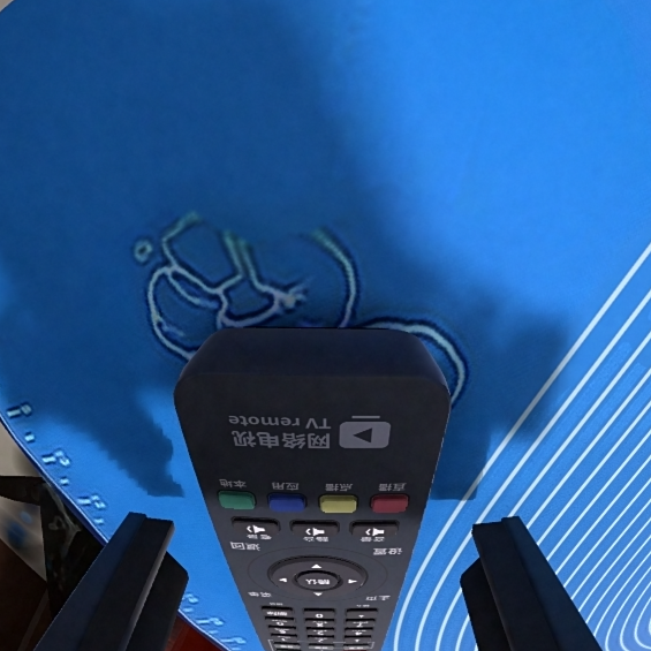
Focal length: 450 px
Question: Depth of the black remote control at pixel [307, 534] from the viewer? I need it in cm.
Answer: 9.3 cm

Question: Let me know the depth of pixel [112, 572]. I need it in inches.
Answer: 3.1 in

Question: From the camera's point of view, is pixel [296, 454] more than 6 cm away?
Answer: yes

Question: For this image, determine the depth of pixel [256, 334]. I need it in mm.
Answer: 80 mm

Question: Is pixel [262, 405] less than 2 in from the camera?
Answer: no

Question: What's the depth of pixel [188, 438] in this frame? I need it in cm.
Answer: 7.8 cm

